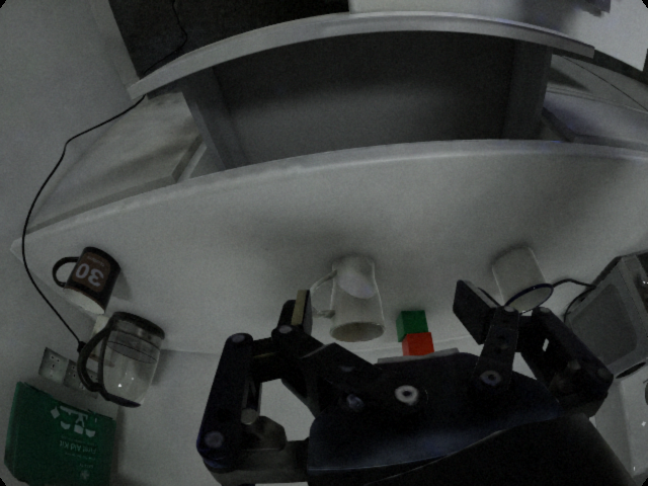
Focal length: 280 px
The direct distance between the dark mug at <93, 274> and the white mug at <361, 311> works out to 16.9 inches.
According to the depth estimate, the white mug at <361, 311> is 12.4 inches from the camera.
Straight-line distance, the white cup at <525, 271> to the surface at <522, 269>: 0.2 inches.
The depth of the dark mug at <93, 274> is 13.5 inches.
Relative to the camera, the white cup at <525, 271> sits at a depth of 13.0 inches.
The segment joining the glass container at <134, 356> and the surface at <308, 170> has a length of 24.6 inches.
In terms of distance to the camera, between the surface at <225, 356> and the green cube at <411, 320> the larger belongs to the green cube at <411, 320>.
